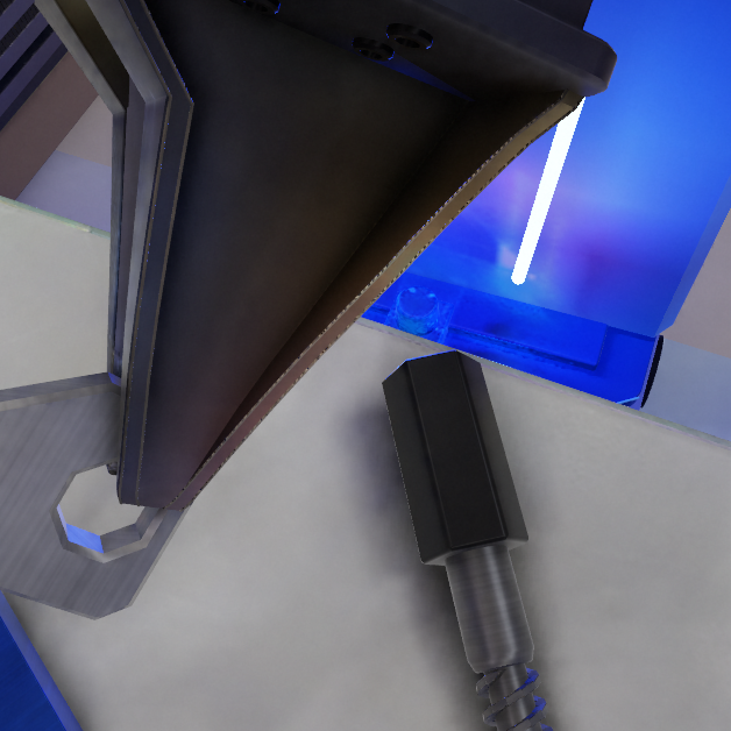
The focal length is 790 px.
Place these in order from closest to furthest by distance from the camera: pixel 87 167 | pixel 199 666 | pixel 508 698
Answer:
1. pixel 508 698
2. pixel 199 666
3. pixel 87 167

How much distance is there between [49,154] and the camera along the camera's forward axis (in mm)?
1265

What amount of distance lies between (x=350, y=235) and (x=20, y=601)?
0.118 meters

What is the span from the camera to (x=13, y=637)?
15.9 cm

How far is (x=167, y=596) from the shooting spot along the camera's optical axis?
0.170 m

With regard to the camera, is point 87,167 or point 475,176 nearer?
point 475,176

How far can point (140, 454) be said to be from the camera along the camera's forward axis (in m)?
0.111

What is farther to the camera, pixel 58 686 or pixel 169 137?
pixel 58 686

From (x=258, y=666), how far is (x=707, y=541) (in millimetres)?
97

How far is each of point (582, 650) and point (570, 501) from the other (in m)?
0.031

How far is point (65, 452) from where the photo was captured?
11.0 cm

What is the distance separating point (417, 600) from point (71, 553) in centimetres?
7.7

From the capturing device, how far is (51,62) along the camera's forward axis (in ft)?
4.444

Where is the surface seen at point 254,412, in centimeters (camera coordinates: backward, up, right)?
(-11.3, -0.7, -1.6)

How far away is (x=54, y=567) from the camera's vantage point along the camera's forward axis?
0.114 m

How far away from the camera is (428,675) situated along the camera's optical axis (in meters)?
0.158

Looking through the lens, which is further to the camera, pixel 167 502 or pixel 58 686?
pixel 58 686

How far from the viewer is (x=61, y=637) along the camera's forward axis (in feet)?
0.551

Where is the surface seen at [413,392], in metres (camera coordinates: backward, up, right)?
(-0.162, -0.006, 0.010)

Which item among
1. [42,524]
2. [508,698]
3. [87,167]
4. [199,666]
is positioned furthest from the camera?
[87,167]

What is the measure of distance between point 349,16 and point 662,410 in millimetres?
958

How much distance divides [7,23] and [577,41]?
1.388 metres

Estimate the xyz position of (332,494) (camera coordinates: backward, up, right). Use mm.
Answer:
(-178, -29, -8)
